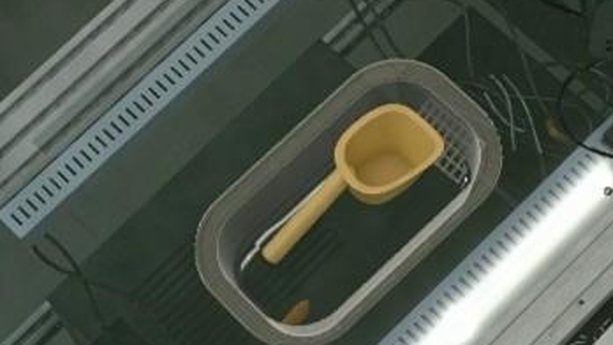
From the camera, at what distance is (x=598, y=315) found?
2.19 m

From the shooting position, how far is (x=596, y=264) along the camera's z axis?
2196 mm

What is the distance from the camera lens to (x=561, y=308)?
218.3cm

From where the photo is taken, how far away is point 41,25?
10.462ft

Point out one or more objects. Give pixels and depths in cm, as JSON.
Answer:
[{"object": "yellow scoop", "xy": [379, 161], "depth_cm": 224.3}, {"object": "tub", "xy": [236, 240], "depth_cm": 221.3}]

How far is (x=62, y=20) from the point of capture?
3189mm

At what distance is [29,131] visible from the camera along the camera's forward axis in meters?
2.31

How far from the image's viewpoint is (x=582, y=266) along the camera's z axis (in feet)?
7.21
